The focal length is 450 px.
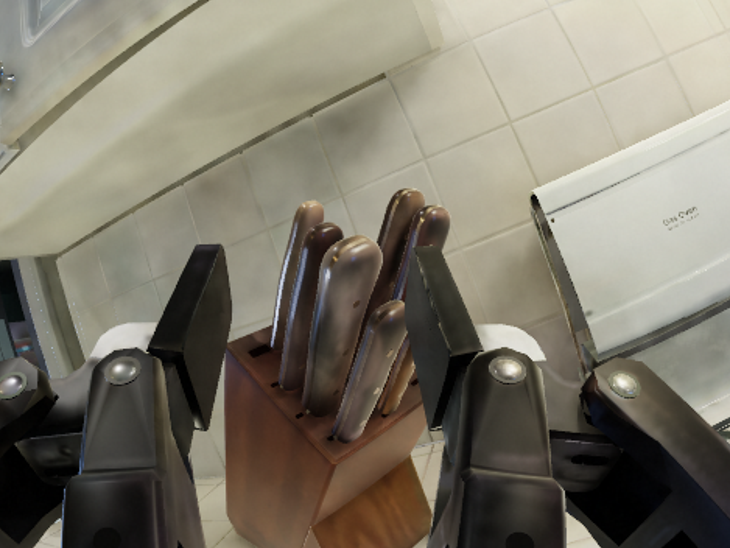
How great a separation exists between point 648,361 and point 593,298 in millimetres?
105

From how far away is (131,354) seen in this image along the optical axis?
6.2cm

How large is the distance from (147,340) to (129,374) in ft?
0.048

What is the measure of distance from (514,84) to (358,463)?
1.401 feet

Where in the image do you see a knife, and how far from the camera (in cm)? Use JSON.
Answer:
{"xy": [375, 360], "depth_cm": 21.1}

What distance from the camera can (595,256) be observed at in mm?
363

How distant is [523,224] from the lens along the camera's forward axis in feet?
1.613

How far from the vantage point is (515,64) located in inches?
18.35

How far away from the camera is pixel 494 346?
77 millimetres

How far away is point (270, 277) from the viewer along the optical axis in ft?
1.916

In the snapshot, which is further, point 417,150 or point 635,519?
point 417,150

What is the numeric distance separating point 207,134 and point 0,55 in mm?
258

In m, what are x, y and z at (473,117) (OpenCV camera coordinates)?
(0.128, -0.177, 0.489)

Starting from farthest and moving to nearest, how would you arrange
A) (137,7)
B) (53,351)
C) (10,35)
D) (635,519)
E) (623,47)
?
(53,351), (623,47), (10,35), (137,7), (635,519)

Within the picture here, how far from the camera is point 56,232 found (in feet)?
1.942

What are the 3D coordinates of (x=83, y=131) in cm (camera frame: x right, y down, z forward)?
(-26.3, -12.8, 34.9)

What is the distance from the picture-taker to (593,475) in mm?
64

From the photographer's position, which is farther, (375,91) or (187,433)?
(375,91)
